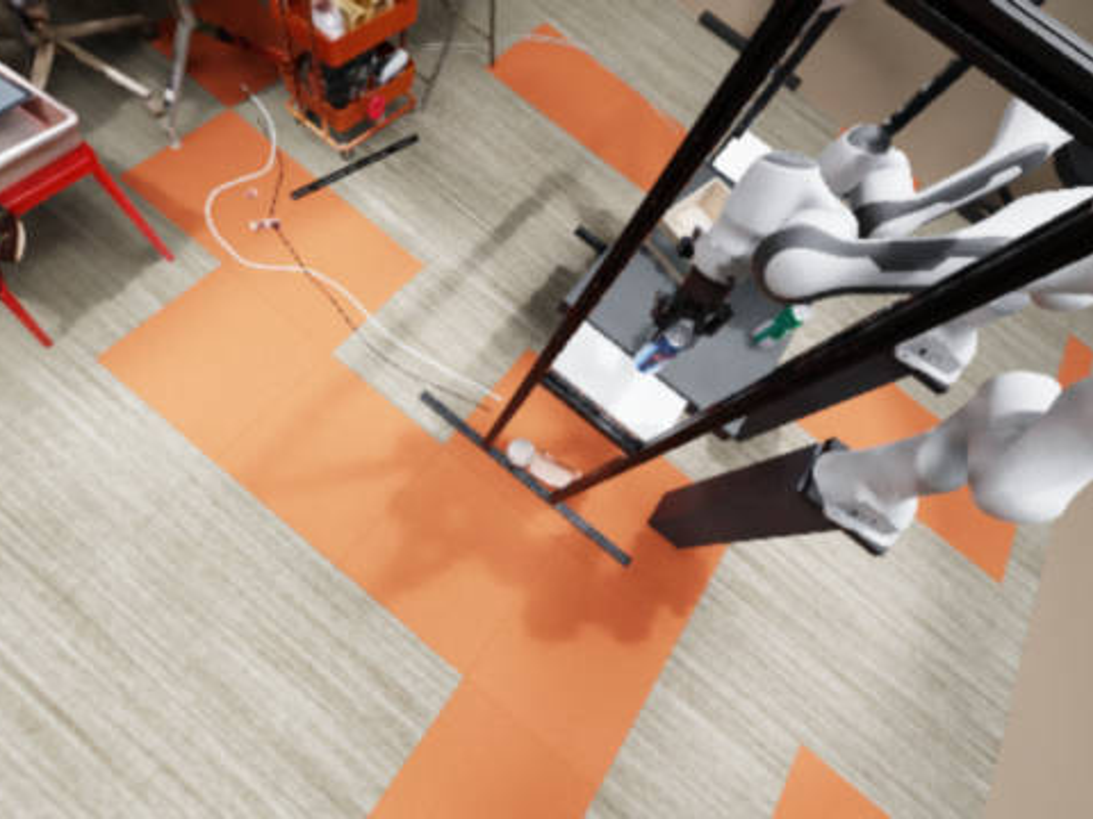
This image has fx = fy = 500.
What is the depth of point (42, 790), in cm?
122.5
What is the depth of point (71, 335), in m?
1.578
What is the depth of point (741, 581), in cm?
175.1
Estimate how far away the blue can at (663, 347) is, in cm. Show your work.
True size ~ 13.4 cm
Endpoints: (635, 370), (689, 327)
Size in the image = sqrt((689 - 635)**2 + (370 - 327)**2) = 69 px
Distance from the camera = focal length * true size / size in the image = 500 * 13.4 / 69 = 97.1 cm
